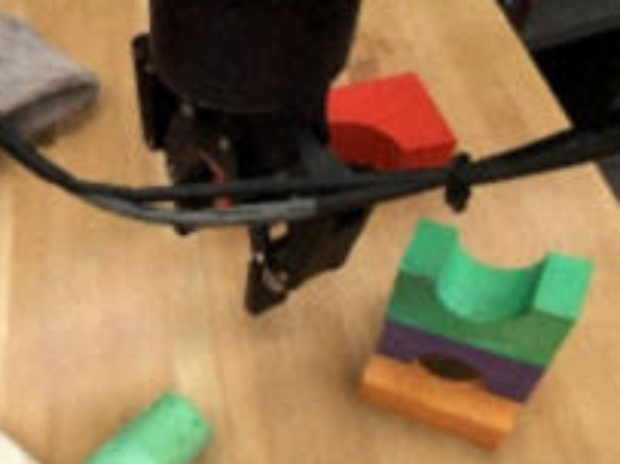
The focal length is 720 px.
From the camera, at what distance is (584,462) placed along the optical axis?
417mm

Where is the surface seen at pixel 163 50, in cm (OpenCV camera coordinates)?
(-5.5, -6.5, 26.9)

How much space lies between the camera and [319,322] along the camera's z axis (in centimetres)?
46.1

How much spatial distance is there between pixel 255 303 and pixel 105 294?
0.486ft

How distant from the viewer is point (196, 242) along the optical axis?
497 millimetres

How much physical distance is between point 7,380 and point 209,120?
21.3 centimetres

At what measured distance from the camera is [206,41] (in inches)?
10.02

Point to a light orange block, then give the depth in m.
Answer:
(432, 392), 0.410 m

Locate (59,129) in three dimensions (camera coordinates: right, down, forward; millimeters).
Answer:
(-200, -85, 567)

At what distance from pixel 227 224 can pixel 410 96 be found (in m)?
0.335

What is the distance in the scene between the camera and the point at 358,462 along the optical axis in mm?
401

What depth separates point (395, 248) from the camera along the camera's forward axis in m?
0.506

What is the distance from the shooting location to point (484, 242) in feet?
1.690

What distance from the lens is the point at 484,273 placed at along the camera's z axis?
395mm

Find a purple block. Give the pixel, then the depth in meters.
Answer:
(508, 373), 0.396 meters
